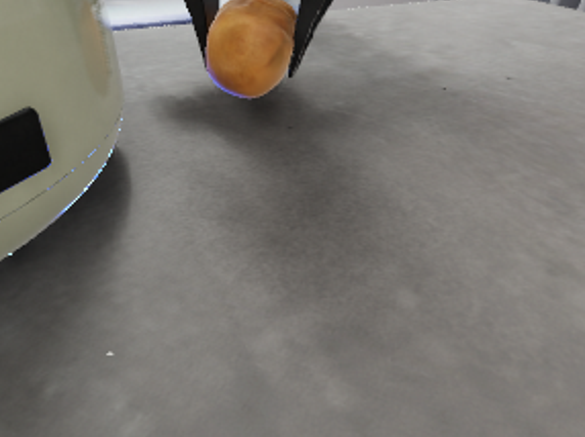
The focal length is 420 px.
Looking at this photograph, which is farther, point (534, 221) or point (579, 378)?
point (534, 221)

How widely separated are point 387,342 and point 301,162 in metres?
0.11

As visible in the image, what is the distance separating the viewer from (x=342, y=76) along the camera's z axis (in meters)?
0.34

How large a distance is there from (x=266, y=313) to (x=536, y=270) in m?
0.11

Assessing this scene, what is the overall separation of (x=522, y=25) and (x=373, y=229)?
0.46m

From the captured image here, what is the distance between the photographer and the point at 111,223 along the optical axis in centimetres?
18.0

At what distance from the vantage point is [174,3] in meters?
0.48

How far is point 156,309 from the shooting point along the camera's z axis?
0.15m

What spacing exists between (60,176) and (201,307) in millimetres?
68

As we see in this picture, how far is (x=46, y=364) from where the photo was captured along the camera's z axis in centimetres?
12.9

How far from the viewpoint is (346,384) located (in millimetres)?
138

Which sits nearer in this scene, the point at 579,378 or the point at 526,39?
the point at 579,378

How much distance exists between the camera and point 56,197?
0.14 m

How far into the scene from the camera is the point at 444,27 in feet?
1.58

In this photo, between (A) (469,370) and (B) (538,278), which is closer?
(A) (469,370)

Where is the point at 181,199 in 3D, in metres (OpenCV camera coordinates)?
(-0.056, -0.011, 0.198)

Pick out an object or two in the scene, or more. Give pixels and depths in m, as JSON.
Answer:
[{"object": "orange brown potato", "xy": [248, 64], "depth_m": 0.237}]

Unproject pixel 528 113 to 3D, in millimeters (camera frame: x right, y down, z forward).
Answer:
(163, -78, 310)
